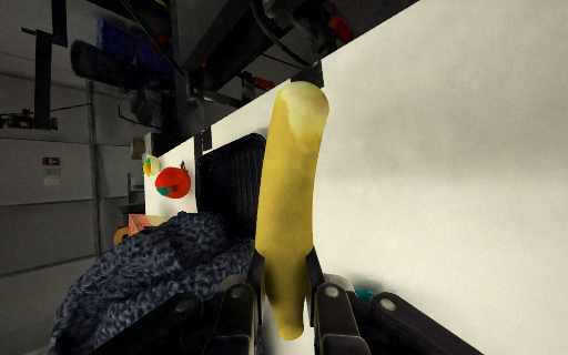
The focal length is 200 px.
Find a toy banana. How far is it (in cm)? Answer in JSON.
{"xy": [285, 262], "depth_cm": 9.9}
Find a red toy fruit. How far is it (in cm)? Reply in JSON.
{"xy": [174, 186], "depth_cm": 48.5}
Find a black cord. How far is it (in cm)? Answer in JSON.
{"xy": [276, 41], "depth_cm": 26.0}
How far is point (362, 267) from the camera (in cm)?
20.3
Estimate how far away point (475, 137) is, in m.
0.142
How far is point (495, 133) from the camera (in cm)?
13.6
